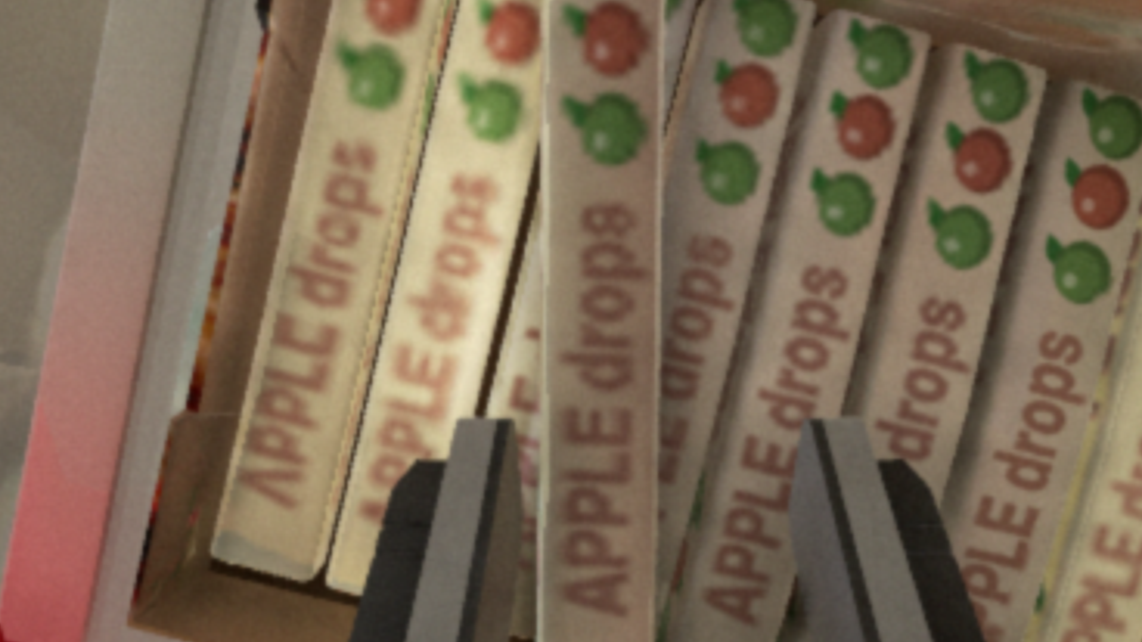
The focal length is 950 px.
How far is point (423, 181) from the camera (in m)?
0.143
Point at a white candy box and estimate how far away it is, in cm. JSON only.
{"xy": [609, 165], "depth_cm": 12.7}
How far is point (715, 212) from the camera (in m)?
0.144
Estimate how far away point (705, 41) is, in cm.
14.1
